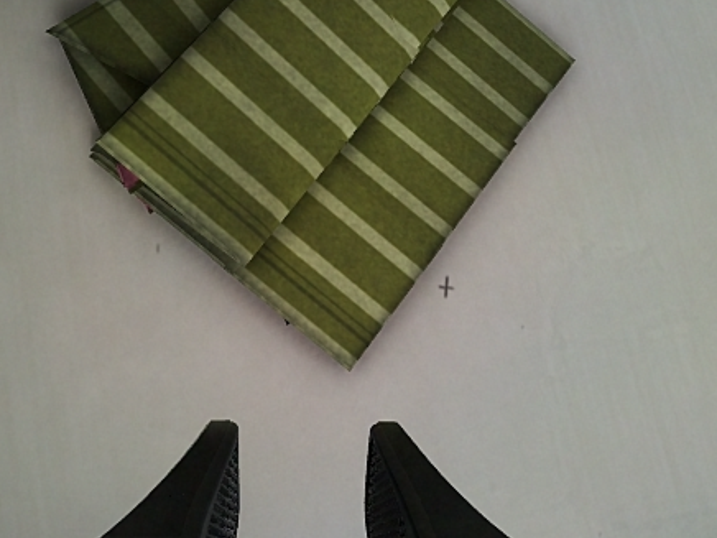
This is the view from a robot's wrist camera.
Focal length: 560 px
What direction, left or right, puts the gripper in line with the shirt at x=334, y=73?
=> Right.
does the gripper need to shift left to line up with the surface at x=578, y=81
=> No.
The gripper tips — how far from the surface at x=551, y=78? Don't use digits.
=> Two hundred sixty-two millimetres.
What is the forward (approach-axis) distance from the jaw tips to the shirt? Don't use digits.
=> One hundred sixty-eight millimetres.
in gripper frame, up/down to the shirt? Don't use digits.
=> Up eighty-five millimetres.
